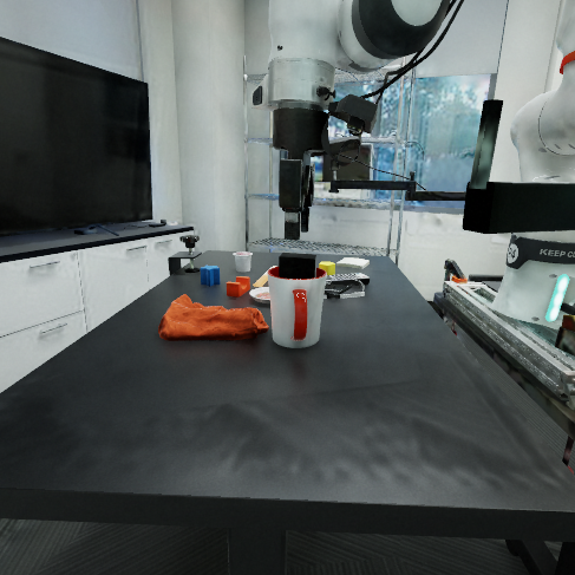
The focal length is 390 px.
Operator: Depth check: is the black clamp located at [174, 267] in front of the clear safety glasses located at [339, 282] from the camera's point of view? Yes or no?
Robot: No
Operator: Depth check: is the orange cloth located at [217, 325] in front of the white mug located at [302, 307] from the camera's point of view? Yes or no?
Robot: No
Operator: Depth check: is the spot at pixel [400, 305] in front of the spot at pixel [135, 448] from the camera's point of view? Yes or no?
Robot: No
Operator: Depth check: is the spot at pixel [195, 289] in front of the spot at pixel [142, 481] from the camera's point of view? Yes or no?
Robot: No
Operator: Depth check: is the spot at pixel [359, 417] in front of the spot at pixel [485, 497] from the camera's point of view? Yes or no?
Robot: No
